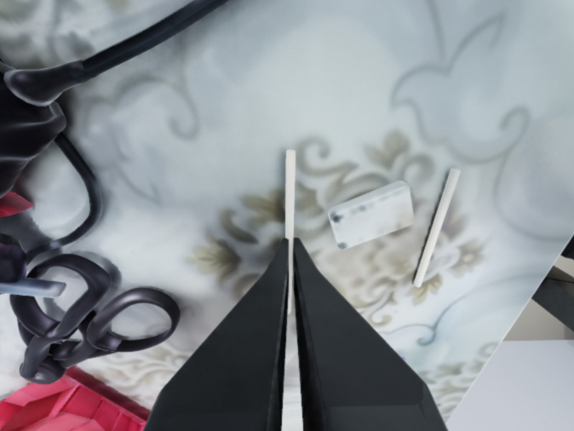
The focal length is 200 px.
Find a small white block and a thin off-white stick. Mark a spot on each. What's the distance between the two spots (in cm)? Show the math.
Small white block: pixel (388, 218), depth ≈ 10.1 cm
Thin off-white stick: pixel (439, 215), depth ≈ 10.7 cm
Gap across the image ≈ 3.0 cm
Depth gap = 10.7 - 10.1 = 0.6 cm
Distance = √(gap across the image² + depth gap²) = √(3.0² + 0.6²) = 3.1 cm
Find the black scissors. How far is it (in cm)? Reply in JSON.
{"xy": [55, 362], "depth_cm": 13.5}
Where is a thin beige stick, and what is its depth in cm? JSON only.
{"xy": [289, 172], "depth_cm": 8.8}
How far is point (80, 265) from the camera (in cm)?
10.1
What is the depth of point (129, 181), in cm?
9.8
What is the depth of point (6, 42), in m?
0.08
